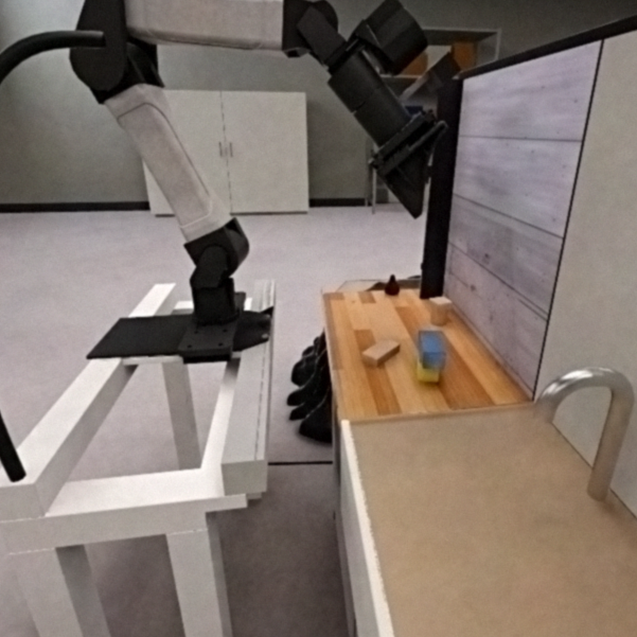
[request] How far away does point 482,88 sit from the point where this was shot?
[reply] Roughly 0.547 m.
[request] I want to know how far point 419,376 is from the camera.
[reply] Point 419,376 sits about 0.542 m away.
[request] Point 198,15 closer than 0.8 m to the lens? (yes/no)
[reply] yes
